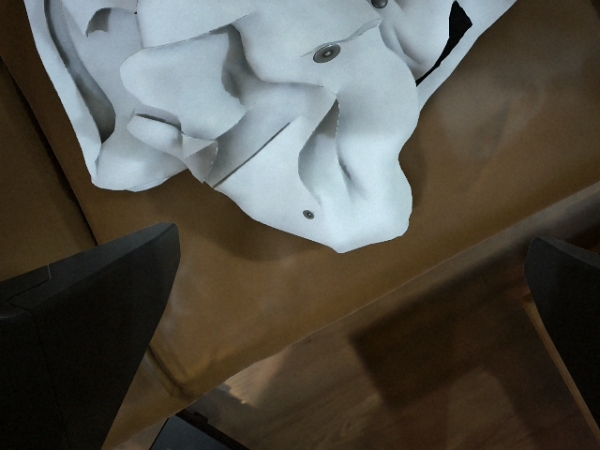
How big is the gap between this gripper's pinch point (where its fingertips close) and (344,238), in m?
0.126

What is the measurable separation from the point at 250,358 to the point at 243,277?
0.072 metres

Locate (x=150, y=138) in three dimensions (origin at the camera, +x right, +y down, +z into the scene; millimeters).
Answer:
(-79, -46, 238)

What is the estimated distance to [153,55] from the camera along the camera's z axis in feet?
0.666

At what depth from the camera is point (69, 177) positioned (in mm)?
348

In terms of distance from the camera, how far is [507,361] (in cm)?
78.2

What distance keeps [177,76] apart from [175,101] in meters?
0.014

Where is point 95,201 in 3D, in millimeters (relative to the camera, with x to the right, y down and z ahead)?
(-154, -18, 339)

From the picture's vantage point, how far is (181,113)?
0.732 ft

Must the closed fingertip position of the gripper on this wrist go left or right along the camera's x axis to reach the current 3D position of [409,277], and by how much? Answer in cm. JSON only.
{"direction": "right", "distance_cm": 7.4}

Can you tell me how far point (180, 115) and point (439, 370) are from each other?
707 mm

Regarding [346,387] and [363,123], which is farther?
[346,387]

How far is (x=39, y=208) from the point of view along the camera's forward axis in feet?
1.121

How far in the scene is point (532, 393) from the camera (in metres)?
0.783

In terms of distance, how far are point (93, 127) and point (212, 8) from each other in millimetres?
136

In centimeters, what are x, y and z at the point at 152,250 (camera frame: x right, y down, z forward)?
(-3.1, 0.5, 9.4)

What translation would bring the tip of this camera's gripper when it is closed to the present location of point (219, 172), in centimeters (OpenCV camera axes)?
(-5.7, -3.6, 13.8)

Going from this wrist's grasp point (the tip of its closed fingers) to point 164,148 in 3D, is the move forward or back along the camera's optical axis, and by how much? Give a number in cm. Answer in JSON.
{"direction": "forward", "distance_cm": 13.1}

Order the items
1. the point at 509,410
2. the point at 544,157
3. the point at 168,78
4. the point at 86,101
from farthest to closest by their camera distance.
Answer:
the point at 509,410, the point at 544,157, the point at 86,101, the point at 168,78

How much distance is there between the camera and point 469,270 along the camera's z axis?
77.7cm

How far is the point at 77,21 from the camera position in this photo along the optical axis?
24.8 cm

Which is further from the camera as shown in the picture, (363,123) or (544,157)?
(544,157)

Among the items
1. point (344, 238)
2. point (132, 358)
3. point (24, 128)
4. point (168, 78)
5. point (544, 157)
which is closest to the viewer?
point (132, 358)

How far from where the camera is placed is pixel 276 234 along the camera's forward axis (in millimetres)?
326

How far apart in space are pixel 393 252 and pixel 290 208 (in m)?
0.125

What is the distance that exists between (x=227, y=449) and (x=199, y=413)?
9.2cm

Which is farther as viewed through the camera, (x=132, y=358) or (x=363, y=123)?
(x=363, y=123)
